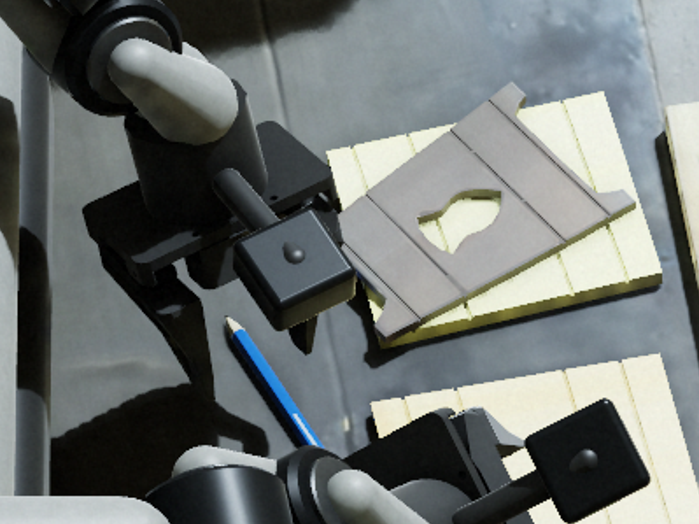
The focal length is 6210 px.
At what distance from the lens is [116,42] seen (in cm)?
272.6

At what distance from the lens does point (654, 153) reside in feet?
9.814

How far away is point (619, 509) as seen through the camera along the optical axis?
2857 millimetres

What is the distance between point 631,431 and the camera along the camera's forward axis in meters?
2.883

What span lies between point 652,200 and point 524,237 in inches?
2.78

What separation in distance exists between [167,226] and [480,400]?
192 millimetres

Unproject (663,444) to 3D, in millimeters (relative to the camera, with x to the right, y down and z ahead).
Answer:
(145, 84, 2878)

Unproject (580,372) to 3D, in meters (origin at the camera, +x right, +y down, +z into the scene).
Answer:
(0.108, 0.052, 2.905)

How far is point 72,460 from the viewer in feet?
9.524

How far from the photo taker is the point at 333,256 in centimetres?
273.9

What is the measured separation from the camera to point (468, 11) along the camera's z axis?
3051 mm

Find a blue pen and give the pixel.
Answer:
(253, 351)

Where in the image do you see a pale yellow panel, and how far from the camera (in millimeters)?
[563, 277], 2938 millimeters

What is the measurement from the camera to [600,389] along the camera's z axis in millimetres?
2899
